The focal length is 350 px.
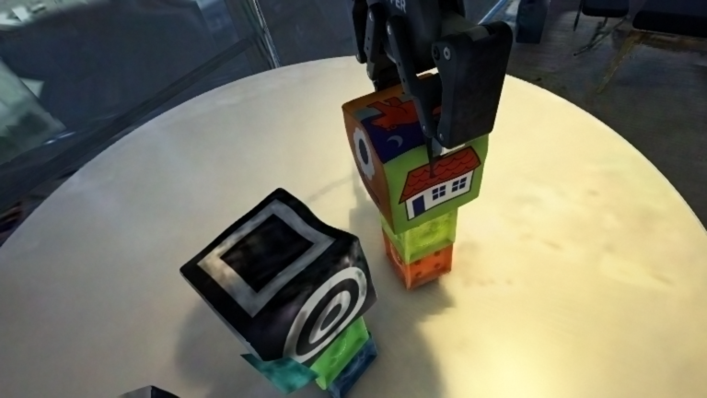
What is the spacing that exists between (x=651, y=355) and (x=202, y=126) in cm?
70.3

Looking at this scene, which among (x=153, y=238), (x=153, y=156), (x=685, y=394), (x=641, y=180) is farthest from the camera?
(x=153, y=156)

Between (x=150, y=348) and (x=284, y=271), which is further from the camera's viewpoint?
(x=150, y=348)

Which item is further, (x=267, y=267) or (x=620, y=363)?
(x=620, y=363)

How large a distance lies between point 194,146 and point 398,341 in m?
0.486

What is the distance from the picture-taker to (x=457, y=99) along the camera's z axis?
0.525 feet

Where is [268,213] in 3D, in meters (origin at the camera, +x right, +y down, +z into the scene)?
(-0.053, 0.009, 0.216)

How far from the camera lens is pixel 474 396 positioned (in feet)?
0.977

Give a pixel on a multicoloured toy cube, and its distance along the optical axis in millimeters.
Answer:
(409, 204), 247 millimeters

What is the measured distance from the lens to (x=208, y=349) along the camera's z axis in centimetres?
36.4

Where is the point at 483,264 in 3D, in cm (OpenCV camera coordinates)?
(14.2, 7.2, 37.7)

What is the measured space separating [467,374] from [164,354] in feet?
1.011

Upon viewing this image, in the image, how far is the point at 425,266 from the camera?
1.178ft

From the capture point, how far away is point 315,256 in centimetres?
18.5

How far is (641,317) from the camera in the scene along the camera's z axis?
12.52 inches

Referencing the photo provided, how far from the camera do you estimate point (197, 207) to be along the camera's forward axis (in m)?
0.510

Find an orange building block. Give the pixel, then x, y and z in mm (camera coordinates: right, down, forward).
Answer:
[414,271], at (63, 74, 357)

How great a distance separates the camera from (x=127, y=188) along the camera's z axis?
0.568m

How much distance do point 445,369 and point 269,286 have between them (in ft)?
0.715
